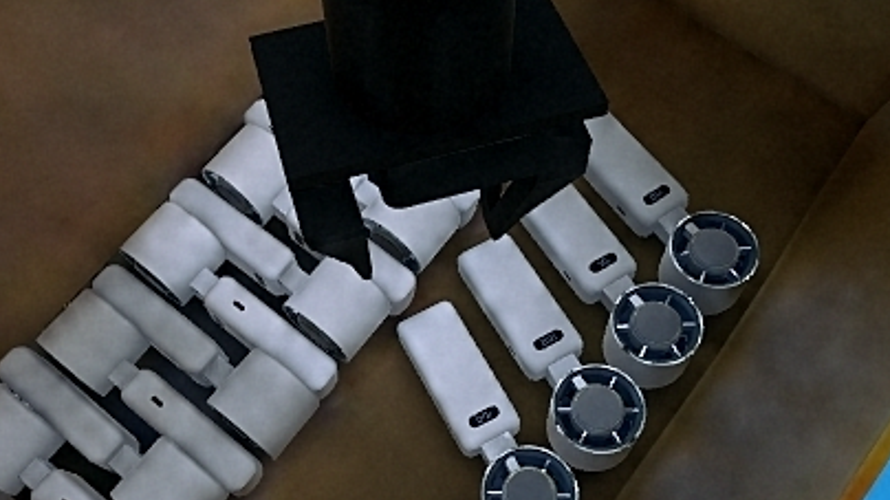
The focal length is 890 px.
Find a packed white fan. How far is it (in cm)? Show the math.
Pixel: (362, 305)
Edge pixels: (185, 179), (371, 334)
Apparent size = √((371 - 185)² + (334 - 179)²) = 242 px
Physical size ≈ 16.8 cm
Depth = focal length · physical size / apparent size = 890 · 16.8 / 242 = 61.8 cm
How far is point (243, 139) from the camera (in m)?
0.607
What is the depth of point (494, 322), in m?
0.595
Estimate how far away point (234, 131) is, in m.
0.670
